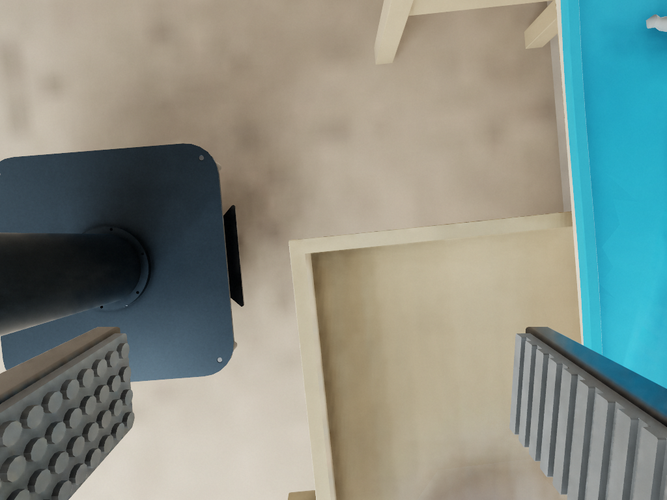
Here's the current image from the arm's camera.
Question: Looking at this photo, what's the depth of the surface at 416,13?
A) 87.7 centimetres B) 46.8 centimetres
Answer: A) 87.7 centimetres

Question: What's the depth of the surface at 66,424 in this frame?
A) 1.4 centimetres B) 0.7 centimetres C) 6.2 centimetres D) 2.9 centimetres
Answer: C) 6.2 centimetres

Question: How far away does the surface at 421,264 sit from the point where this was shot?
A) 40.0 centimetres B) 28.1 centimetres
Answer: B) 28.1 centimetres

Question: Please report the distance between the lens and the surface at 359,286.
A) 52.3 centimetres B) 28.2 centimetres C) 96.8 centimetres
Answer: B) 28.2 centimetres

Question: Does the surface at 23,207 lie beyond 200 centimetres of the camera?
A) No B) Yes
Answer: A) No

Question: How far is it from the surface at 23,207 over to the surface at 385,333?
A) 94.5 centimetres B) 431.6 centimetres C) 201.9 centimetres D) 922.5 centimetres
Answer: A) 94.5 centimetres

